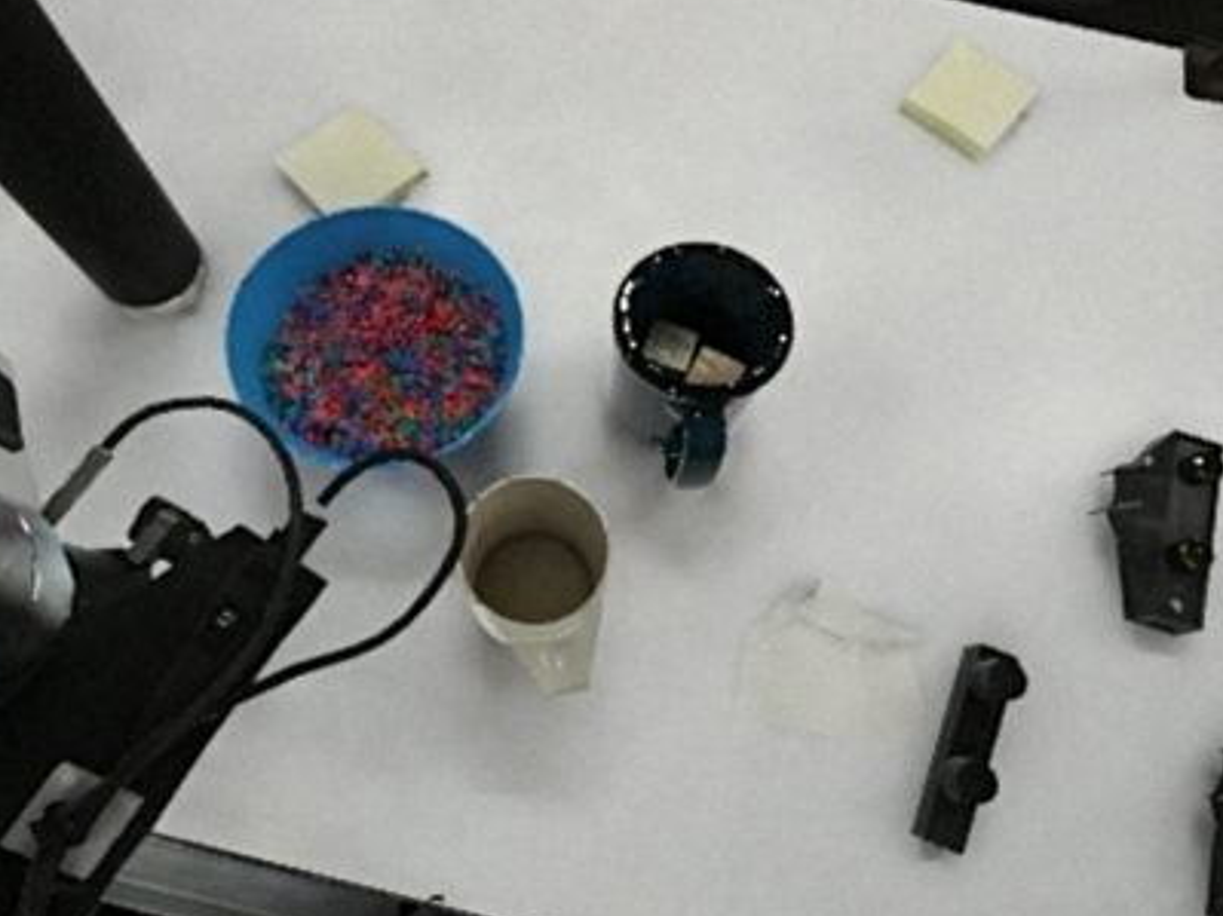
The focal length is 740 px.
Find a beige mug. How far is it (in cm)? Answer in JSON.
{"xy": [550, 598], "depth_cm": 46.1}
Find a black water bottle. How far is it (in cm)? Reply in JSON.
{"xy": [26, 99], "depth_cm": 34.4}
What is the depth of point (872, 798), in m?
0.441
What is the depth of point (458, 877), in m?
0.420
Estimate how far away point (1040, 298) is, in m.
0.539
